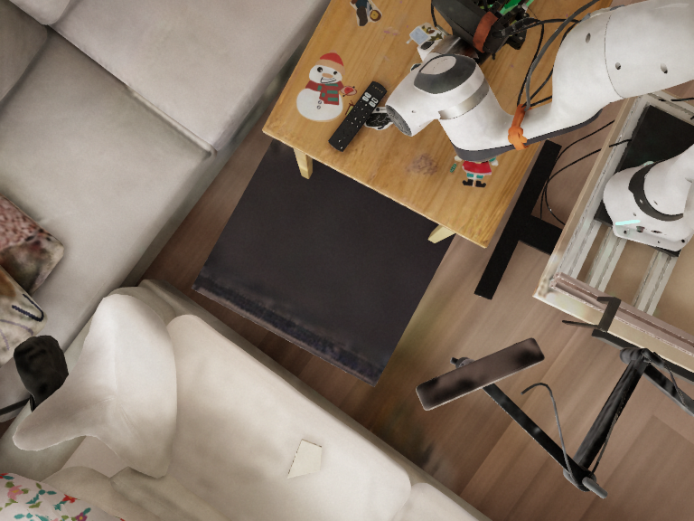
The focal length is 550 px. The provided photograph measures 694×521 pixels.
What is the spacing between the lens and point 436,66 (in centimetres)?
88.0

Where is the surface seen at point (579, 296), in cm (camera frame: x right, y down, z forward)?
(53.1, 8.1, 126.1)

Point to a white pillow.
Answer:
(110, 377)

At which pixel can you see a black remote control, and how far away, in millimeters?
(346, 137), 1078 millimeters

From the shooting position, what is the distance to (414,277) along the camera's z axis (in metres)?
1.600

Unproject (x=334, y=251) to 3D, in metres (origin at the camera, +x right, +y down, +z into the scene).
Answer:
(-0.035, -0.025, 1.599)

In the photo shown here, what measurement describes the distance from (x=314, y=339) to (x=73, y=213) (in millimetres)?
784

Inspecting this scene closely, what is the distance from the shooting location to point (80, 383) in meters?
1.349

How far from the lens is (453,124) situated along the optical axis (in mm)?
890

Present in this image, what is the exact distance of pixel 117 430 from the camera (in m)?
1.390

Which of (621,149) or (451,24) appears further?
(621,149)

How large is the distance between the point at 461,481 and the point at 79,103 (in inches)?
69.92

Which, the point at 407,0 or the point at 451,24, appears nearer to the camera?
the point at 451,24

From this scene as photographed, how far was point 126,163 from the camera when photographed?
161.1cm

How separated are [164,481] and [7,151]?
1043 mm

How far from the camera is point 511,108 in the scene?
1.103 meters

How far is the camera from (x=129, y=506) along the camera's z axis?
1405 millimetres

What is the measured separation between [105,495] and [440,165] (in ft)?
3.769

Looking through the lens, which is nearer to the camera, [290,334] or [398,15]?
[398,15]
